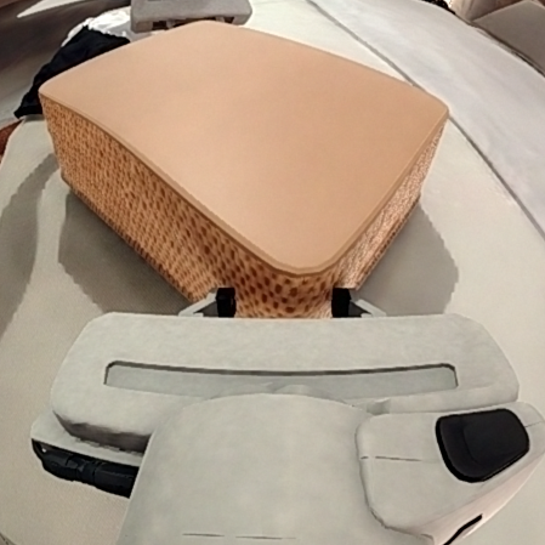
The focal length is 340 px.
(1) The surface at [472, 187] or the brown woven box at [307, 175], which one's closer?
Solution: brown woven box at [307, 175]
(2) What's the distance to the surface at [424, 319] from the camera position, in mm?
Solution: 151
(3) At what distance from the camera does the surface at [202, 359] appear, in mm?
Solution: 134
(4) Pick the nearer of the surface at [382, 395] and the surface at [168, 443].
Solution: surface at [168, 443]
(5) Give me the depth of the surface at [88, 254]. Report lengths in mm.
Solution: 352
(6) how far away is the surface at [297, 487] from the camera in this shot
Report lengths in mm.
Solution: 59
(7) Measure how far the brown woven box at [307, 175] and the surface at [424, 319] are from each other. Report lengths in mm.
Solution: 112
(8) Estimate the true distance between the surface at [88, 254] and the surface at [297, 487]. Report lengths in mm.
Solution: 370
